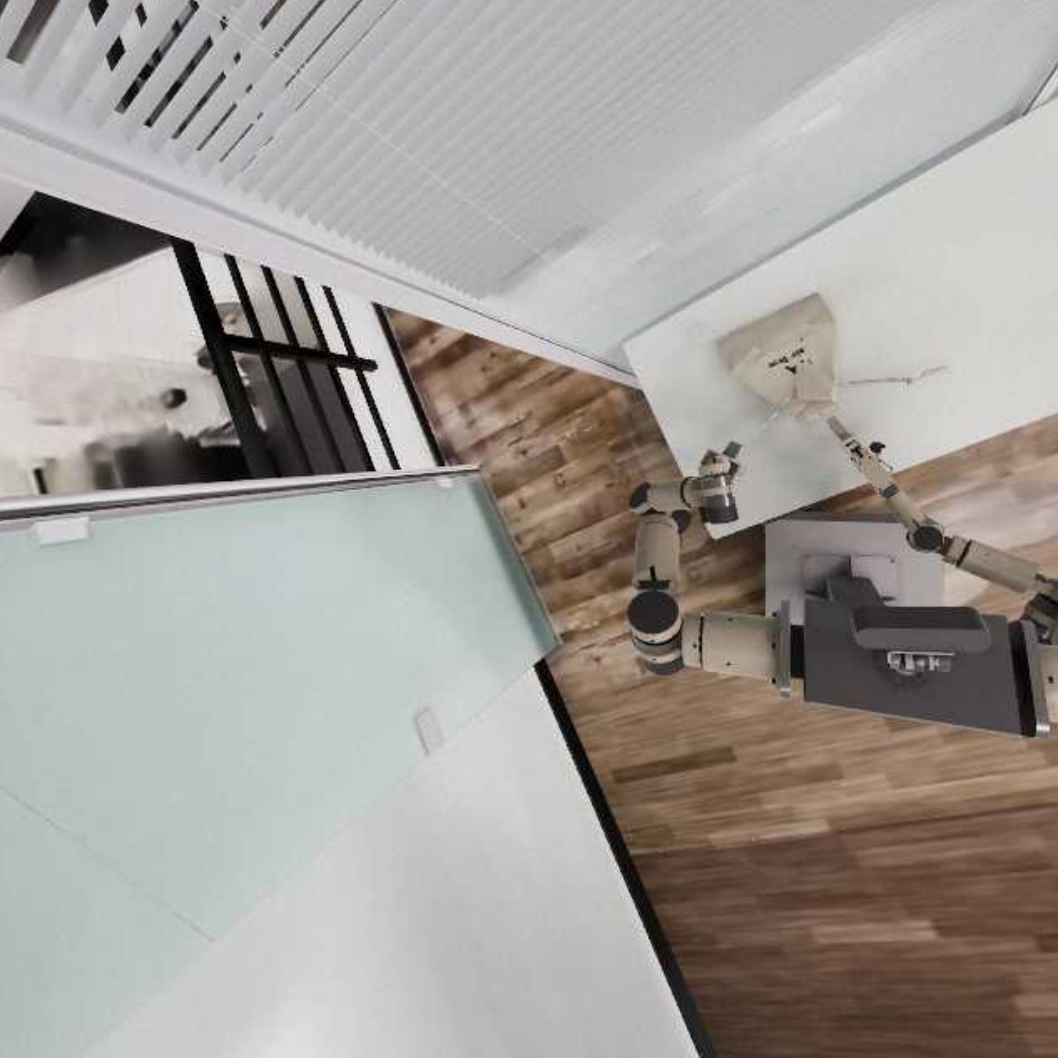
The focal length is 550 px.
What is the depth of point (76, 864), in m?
0.94
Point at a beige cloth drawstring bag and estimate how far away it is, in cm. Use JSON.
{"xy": [789, 360], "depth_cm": 134.8}
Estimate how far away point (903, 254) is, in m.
1.27
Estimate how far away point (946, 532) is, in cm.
189.5
